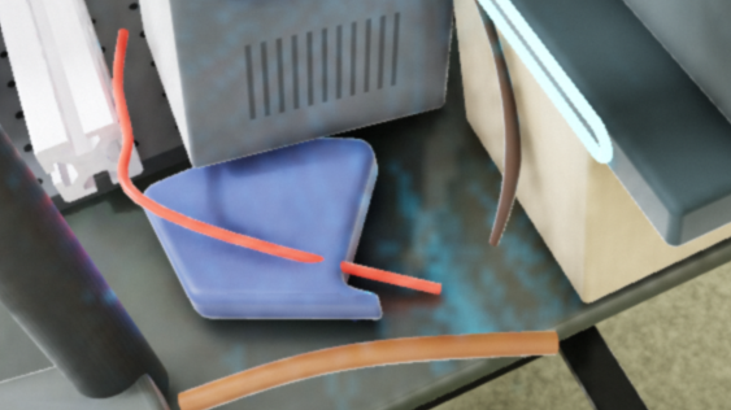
Input: Which one is less deep in the scene, pixel 269,88 or pixel 723,27?
Output: Of pixel 269,88 and pixel 723,27, the lower depth value goes to pixel 723,27.
Input: Which one is less deep in the scene, pixel 242,62 or pixel 656,301?
Output: Of pixel 242,62 and pixel 656,301, the lower depth value goes to pixel 242,62.
Input: Give the depth of pixel 360,7 relative to the camera. I need it in millimetres.
Output: Pixel 360,7 lies at roughly 454 millimetres from the camera.
Input: I want to know how far pixel 191,335 is from the camera. I need it in millimetres.
Output: In this image, the depth of pixel 191,335 is roughly 478 millimetres.
Input: Give me the direct distance from pixel 242,62 to pixel 269,88. I need it in millimetres.
Output: Pixel 242,62 and pixel 269,88 are 22 millimetres apart.
Input: i need the depth for pixel 359,190
I need it in millimetres.
Output: From where the picture was taken, pixel 359,190 is about 484 millimetres away.
